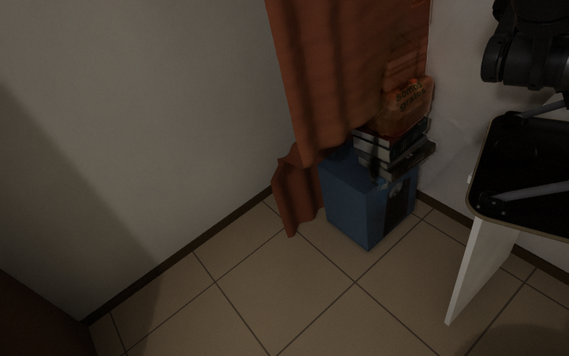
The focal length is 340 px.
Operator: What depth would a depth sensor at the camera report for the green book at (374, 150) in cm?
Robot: 128
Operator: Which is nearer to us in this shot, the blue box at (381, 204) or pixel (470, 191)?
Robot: pixel (470, 191)
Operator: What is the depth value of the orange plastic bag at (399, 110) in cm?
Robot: 115
